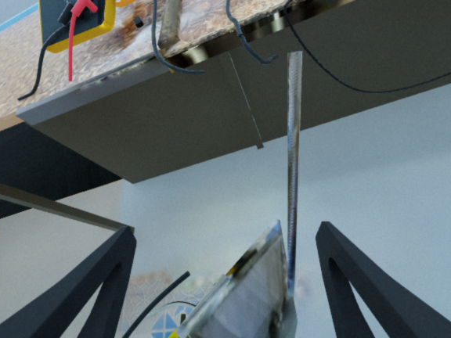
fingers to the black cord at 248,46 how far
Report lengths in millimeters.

266mm

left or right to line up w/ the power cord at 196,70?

left

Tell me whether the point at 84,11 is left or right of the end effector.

left

